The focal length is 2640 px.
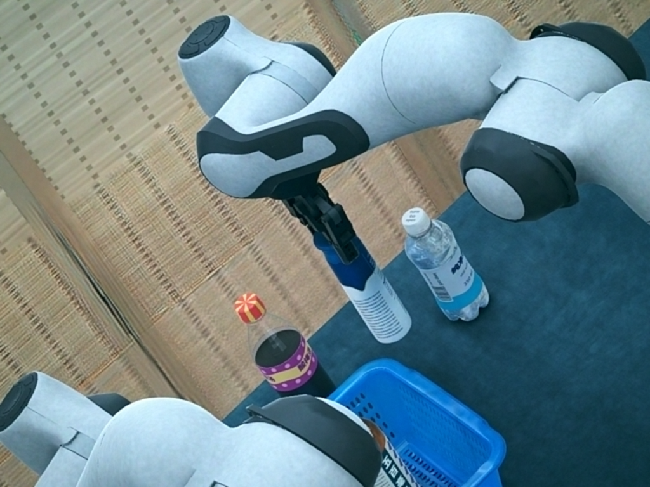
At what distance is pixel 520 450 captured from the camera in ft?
9.859

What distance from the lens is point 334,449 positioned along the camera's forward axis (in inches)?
82.61

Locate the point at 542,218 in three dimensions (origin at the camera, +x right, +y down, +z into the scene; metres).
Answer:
(0.268, -0.031, 3.260)

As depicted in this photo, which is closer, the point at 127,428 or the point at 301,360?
the point at 127,428

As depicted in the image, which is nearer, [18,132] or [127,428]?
[127,428]

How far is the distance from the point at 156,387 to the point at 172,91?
0.481m

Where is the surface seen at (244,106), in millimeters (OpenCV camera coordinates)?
(-85, -144, 2760)

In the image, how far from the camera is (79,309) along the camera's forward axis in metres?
3.799

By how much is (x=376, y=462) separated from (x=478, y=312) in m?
1.082

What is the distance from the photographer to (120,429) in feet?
7.171

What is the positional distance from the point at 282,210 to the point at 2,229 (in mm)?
439

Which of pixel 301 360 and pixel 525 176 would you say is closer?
pixel 525 176

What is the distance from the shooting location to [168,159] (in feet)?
12.334

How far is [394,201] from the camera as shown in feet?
13.022

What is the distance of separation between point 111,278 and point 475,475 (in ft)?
3.524

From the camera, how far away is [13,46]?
3.569 metres

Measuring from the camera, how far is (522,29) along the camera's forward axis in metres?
3.900

